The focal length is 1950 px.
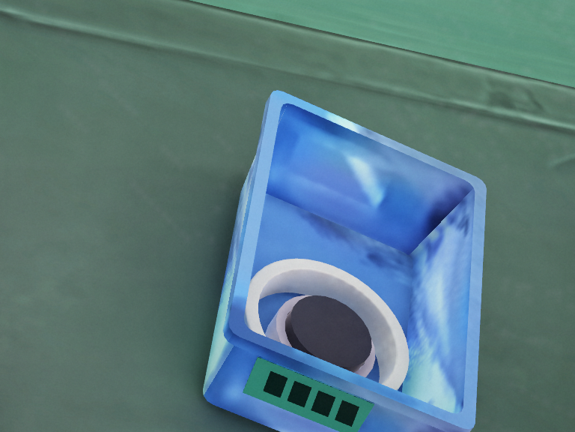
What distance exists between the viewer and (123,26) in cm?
103.3

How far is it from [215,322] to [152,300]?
3.2cm

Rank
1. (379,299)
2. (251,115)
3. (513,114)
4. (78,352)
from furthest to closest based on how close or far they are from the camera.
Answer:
(513,114)
(251,115)
(379,299)
(78,352)

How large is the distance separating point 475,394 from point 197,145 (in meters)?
0.21

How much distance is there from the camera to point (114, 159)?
96.0 cm

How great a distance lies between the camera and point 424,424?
86.3 cm

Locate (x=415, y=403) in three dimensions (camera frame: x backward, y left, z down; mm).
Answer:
(-852, -56, 82)

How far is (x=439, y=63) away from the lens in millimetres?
1138

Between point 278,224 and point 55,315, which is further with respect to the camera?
point 278,224

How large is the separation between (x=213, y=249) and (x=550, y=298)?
0.20 metres

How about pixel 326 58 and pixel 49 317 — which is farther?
pixel 326 58

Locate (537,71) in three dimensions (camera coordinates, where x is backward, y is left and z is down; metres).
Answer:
(-1.189, -0.153, -0.088)

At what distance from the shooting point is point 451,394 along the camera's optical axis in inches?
34.70

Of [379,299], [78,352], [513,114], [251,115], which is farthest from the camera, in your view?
[513,114]

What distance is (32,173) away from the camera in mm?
928

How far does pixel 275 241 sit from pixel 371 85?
16.2 centimetres

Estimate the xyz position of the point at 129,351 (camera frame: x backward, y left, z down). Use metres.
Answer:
(-0.879, 0.071, 0.061)

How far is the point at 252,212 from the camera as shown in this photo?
2.918 feet

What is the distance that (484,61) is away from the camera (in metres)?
1.17

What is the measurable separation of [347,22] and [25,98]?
0.808ft

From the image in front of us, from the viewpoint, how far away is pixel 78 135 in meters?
0.96

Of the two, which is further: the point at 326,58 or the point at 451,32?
the point at 451,32

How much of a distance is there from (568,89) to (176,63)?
0.27m
